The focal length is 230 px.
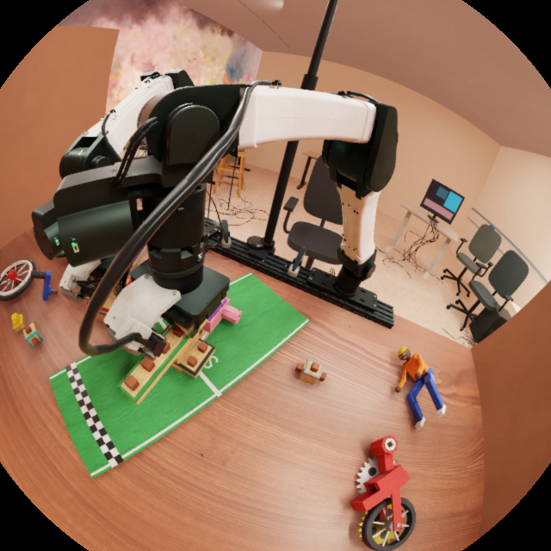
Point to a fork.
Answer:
(375, 494)

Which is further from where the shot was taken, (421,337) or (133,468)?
(421,337)

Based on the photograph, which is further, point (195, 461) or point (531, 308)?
point (531, 308)

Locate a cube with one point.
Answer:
[32, 334]

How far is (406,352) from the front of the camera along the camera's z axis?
0.437m

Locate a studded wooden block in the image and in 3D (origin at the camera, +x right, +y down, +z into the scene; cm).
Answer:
[193, 368], at (-13.0, 14.8, 32.7)

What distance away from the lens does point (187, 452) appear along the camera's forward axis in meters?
0.250

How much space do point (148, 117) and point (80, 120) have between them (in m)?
0.916

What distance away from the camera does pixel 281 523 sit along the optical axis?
190 mm

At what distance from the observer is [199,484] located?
0.217 m

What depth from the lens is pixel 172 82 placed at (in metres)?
0.277

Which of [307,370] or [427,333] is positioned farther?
[427,333]

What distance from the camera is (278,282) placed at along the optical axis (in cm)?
58.8

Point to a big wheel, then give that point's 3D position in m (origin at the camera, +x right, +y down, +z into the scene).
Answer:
[15,291], at (-0.599, 0.037, 0.281)

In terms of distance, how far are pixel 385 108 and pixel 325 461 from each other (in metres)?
0.501

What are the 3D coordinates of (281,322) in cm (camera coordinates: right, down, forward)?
(1.4, 10.1, 48.6)

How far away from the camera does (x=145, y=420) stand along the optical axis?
0.263 m

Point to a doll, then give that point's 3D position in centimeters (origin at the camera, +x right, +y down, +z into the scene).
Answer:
(421, 378), at (32.8, 23.1, 40.7)

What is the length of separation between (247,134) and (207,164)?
0.099m

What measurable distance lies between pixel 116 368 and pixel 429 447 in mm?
622

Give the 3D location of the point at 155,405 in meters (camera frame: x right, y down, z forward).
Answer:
(-0.190, 0.206, 0.287)

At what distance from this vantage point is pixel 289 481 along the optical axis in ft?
0.808
